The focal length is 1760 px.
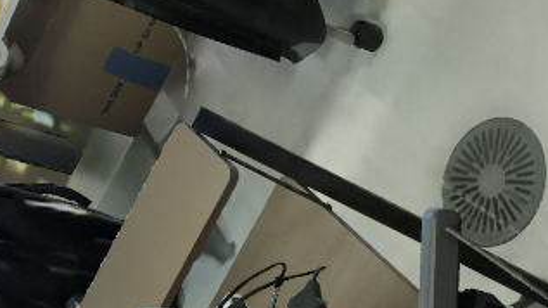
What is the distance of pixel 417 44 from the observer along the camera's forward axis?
325.5cm

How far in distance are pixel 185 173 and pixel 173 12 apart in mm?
716

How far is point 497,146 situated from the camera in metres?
3.066

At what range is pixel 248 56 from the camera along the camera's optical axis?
11.767 ft

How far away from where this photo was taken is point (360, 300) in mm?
2244

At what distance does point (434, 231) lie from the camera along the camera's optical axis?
161.7 cm

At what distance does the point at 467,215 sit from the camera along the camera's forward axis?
121.25 inches

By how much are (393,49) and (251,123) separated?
383 millimetres

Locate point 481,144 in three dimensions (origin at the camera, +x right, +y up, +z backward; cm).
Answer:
(36.4, 1.7, -309.2)

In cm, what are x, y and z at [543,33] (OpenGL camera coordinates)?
(46.8, 20.8, -304.6)

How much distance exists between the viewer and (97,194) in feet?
12.599

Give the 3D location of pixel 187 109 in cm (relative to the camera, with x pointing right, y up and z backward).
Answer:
(-18.0, 9.2, -368.6)

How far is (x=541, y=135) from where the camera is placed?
118.13 inches

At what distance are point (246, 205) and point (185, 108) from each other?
30.7 cm

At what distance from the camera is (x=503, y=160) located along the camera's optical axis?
304.8cm
